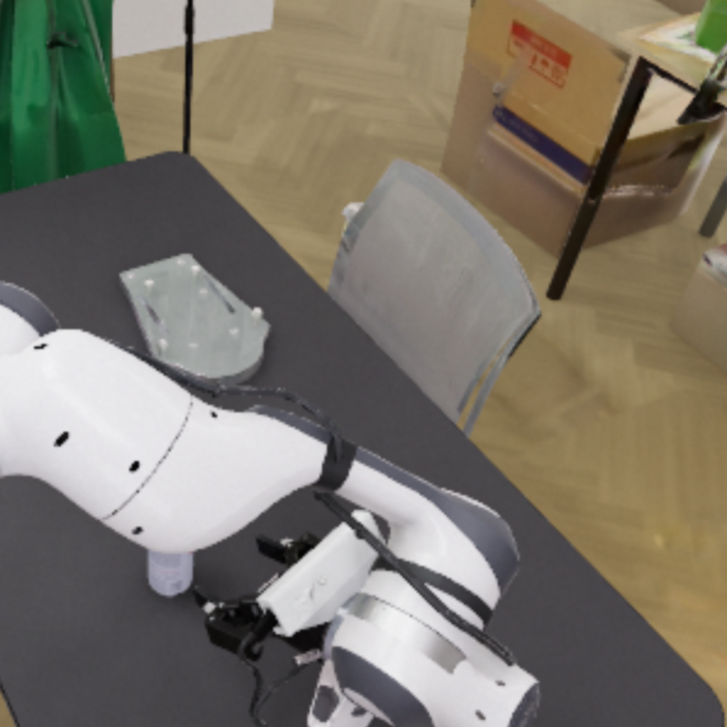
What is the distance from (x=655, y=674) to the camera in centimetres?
112.8

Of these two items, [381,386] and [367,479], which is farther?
[381,386]

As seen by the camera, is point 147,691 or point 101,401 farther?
point 147,691

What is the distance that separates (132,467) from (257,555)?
56.2 centimetres

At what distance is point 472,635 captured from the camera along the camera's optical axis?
28.22 inches

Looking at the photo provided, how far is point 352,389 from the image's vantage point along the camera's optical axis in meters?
1.378

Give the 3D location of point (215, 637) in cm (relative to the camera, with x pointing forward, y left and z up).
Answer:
(89.5, 14.3, -26.3)

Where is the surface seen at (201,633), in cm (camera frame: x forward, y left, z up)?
(106.3, 18.6, -30.7)

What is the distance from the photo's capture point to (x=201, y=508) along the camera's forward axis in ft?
2.067

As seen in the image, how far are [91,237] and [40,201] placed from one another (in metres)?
0.140

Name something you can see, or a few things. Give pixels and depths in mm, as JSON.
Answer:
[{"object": "metal plate", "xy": [174, 335], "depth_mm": 1371}]

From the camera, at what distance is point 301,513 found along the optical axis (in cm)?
120.5

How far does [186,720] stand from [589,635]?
1.574ft

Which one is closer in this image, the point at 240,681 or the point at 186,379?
the point at 186,379

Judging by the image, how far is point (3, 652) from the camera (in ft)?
3.294

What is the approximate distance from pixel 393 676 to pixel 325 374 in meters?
0.728

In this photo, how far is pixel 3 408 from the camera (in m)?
0.603

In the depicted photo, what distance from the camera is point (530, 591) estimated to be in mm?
1180
